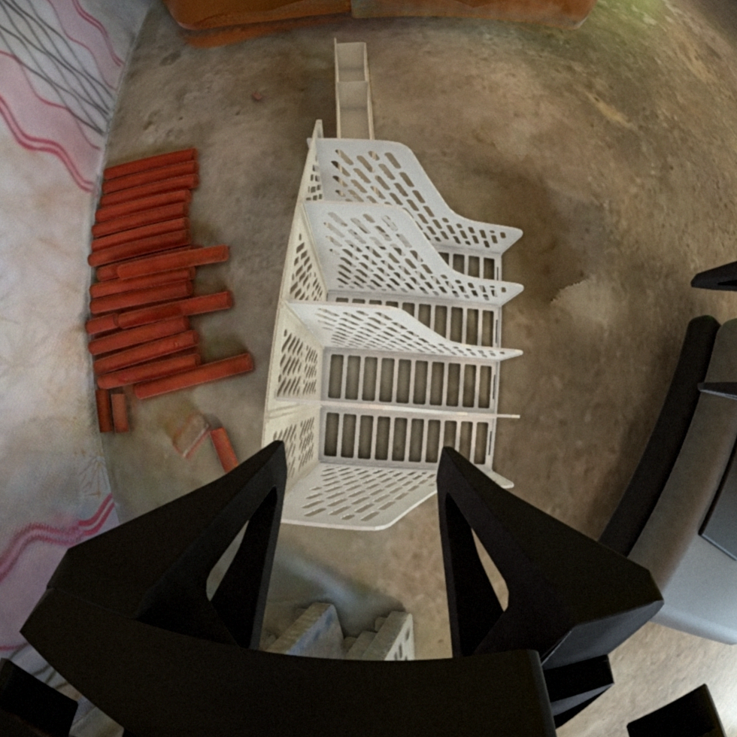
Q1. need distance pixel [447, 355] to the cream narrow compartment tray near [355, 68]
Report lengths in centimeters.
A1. 58.1

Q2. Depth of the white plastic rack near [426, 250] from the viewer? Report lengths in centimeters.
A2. 35.8

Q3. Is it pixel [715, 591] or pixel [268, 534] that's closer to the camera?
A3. pixel [268, 534]

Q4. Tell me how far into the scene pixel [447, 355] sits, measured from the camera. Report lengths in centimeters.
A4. 52.0

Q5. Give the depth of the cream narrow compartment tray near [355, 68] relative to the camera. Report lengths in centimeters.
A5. 56.0

